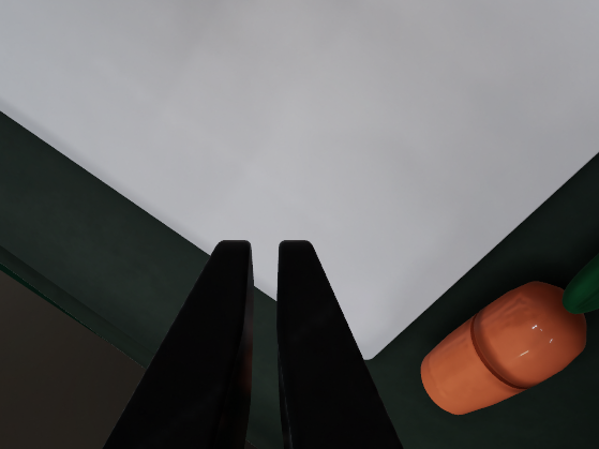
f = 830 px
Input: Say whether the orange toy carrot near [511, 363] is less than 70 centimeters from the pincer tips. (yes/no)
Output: Yes.
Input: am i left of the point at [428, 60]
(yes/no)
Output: Yes.
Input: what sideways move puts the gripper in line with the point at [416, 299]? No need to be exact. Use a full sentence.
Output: The sideways correction needed to align the end effector with the point at [416, 299] is 6 centimeters right.
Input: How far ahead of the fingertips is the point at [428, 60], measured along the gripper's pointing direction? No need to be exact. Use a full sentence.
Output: The approach-axis offset between the TCP and the point at [428, 60] is 20 centimeters.
